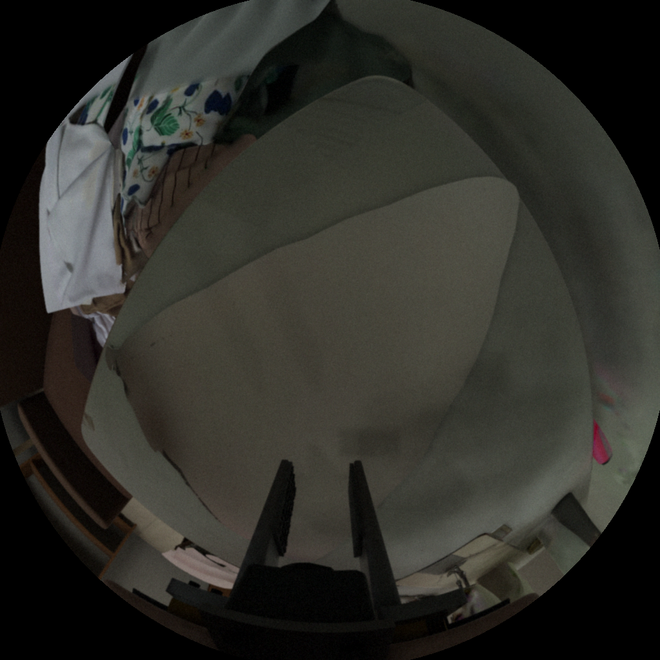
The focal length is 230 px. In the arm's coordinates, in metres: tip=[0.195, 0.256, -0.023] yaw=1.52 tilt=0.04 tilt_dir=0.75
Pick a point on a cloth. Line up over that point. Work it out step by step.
Cloth: pixel (198, 109)
Where the gripper would land: (321, 439)
Offset right in the picture ≈ -0.165 m
Offset up in the picture ≈ 0.361 m
Picture right, in the arm's axes = (cos(yaw), sin(yaw)) = (cos(1.52), sin(1.52)) = (0.051, 0.999)
Picture up, in the arm's axes = (-sin(yaw), cos(yaw)) = (-0.999, 0.051)
Move = offset right × picture right + offset up × picture up = -0.165 × (0.051, 0.999) + 0.361 × (-0.999, 0.051) = (-0.369, -0.146) m
Goal = tip + move = (0.195, 0.256) + (-0.369, -0.146) = (-0.174, 0.110) m
Distance to move = √((-0.369)² + (-0.146)²) = 0.397 m
Lined up before the move (within 0.02 m)? 0.397 ≥ 0.02, so no
